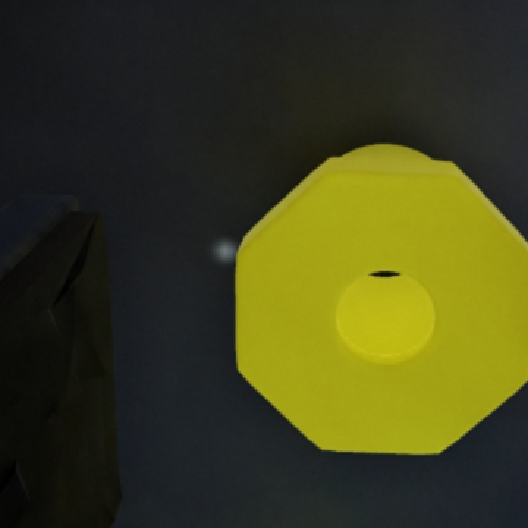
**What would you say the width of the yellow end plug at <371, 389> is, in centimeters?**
2.3 centimeters

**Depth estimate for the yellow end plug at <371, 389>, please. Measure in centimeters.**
8.4 centimeters

